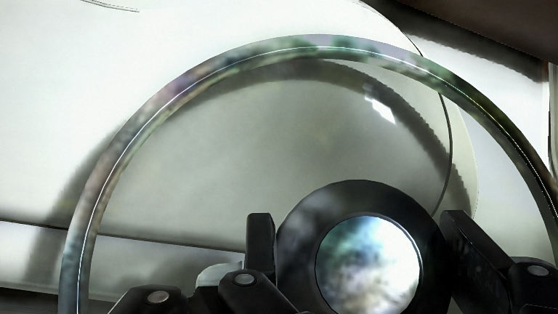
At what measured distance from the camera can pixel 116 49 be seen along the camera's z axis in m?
0.25

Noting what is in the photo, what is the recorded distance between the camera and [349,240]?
0.15m

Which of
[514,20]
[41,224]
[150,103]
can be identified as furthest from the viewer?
[514,20]

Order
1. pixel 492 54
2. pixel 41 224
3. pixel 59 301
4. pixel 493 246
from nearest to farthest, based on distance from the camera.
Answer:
pixel 493 246 < pixel 59 301 < pixel 41 224 < pixel 492 54

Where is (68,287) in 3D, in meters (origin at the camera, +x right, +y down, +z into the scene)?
(-0.072, 0.045, 0.186)

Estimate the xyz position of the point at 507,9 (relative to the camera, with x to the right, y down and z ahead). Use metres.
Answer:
(0.105, -0.068, 0.249)

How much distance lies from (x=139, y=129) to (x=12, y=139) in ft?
0.23

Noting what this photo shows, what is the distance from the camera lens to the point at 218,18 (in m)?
0.25

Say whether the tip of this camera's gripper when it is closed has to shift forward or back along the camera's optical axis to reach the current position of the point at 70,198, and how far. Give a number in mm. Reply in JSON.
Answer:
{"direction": "forward", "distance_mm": 61}

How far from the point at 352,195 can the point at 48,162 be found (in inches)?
5.64

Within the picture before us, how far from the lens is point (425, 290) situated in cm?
15.1

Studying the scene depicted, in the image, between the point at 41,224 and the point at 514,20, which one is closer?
the point at 41,224

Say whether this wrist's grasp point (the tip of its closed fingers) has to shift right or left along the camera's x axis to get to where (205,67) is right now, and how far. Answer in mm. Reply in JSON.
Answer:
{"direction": "left", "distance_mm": 52}

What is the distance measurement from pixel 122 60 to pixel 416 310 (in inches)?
6.73

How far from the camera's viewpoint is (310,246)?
0.497ft

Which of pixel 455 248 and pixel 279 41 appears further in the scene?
pixel 279 41

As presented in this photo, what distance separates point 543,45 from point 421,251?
16.5 centimetres

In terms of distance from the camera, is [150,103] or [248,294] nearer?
[248,294]

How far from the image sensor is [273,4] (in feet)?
0.81

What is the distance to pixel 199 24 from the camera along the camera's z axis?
0.25m

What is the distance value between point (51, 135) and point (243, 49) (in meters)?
0.09

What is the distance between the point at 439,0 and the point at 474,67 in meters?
0.04

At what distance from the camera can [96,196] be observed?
0.19 metres

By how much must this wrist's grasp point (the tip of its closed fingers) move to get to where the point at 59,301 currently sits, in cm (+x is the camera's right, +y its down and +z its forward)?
(-9.8, 2.5, 1.5)

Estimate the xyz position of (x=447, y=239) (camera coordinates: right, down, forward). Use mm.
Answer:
(50, 24, 160)

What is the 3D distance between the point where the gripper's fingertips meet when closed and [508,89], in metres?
0.15

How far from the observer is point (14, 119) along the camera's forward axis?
23.6 cm
